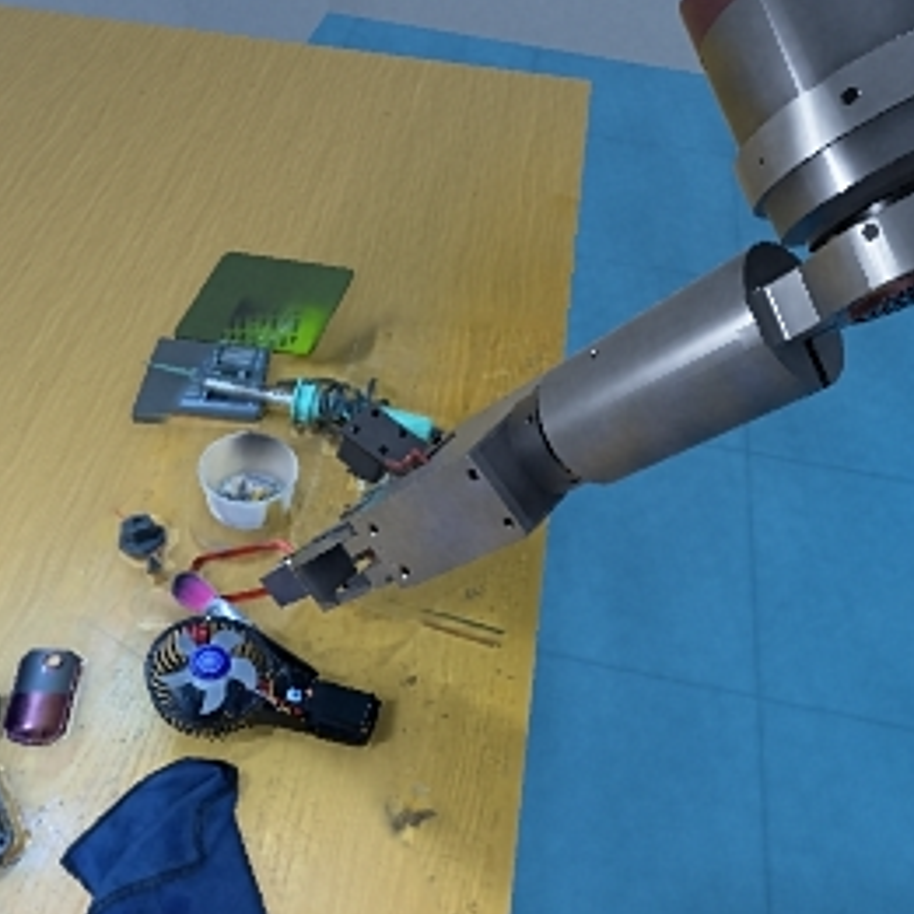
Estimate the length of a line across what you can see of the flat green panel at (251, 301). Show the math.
Actual size ≈ 11.4 cm
Edge pixels: (200, 294), (331, 313)
Size in pixels = √((331 - 200)² + (313 - 294)²) = 132 px
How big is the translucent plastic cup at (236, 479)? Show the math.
Actual size ≈ 6.6 cm
Edge pixels: (200, 479), (293, 479)
Size in pixels = 293 - 200 = 93 px
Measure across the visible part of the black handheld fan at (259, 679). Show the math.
Actual size ≈ 11.7 cm
Edge pixels: (143, 674), (338, 683)
Size in pixels = √((338 - 143)² + (683 - 674)²) = 195 px
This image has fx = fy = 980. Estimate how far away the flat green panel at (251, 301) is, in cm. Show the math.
Depth = focal length · actual size / size in pixels = 980 · 11.4 / 132 = 84.6 cm
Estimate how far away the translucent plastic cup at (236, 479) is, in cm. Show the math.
Depth = focal length · actual size / size in pixels = 980 · 6.6 / 93 = 69.5 cm
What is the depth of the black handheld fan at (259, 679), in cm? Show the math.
Depth = focal length · actual size / size in pixels = 980 · 11.7 / 195 = 58.8 cm
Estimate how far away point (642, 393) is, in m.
0.325
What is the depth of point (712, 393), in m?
0.310
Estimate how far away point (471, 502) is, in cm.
37.8
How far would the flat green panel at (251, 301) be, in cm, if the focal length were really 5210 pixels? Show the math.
Depth = focal length · actual size / size in pixels = 5210 · 11.4 / 132 = 450.0 cm
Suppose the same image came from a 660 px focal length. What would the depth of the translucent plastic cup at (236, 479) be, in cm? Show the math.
Depth = focal length · actual size / size in pixels = 660 · 6.6 / 93 = 46.8 cm
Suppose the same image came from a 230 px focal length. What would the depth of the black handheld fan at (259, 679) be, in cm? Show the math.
Depth = focal length · actual size / size in pixels = 230 · 11.7 / 195 = 13.8 cm
